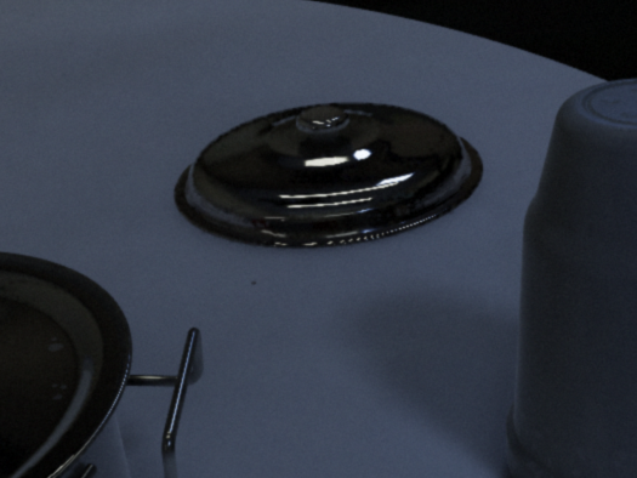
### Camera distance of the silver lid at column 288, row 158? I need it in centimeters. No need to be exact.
31

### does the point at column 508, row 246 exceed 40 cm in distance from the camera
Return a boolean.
false

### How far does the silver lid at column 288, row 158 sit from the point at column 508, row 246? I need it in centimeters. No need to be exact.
7

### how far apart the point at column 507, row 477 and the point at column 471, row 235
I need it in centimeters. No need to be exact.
10

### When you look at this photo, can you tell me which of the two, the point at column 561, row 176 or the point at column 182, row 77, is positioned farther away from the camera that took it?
point at column 182, row 77

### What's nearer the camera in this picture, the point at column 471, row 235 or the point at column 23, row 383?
point at column 23, row 383

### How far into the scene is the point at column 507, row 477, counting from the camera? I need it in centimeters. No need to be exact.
20

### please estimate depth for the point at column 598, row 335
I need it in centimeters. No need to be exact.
16

